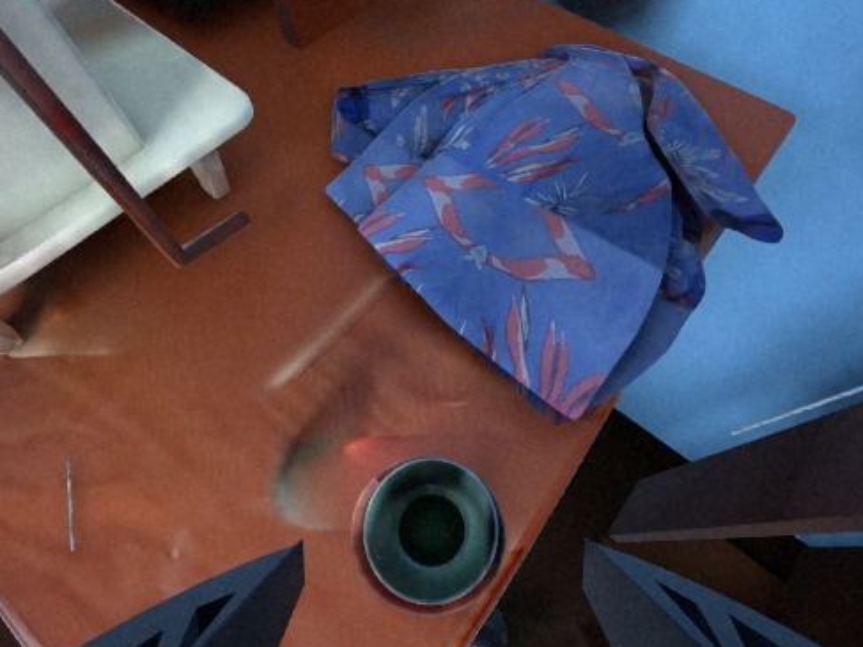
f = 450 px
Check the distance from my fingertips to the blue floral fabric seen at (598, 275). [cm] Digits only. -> 16
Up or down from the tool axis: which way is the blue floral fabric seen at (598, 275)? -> up
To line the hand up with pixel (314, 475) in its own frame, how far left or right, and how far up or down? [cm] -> left by 5 / down by 3
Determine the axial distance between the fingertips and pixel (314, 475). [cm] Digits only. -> 9
